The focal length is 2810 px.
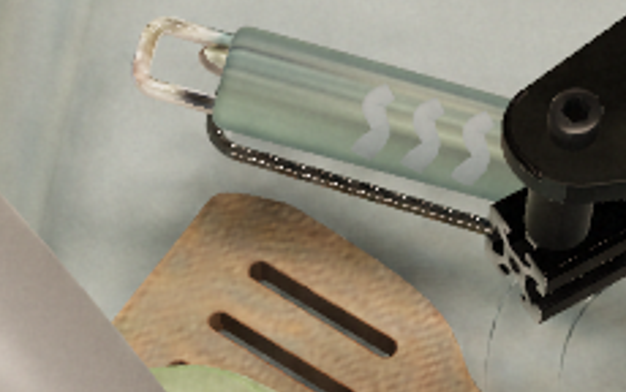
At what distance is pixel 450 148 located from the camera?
38.0 cm

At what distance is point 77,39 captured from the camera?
0.432 metres

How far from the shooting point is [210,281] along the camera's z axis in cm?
41.3

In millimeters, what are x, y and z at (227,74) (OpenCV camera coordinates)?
(-12, -16, 380)

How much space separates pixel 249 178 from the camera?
42.9cm

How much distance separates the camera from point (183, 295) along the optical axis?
41.2cm

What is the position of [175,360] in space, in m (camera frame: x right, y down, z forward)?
(-0.020, 0.024, 0.407)

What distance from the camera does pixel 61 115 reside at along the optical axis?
427 millimetres

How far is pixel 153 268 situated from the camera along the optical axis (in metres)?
0.422

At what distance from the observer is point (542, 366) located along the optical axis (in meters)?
0.413

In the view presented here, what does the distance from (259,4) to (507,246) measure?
17.3cm

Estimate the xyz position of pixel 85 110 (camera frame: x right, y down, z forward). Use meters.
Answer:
(-0.035, -0.013, 0.435)

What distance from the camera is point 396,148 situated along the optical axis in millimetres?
381

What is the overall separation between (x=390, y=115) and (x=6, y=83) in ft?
0.177
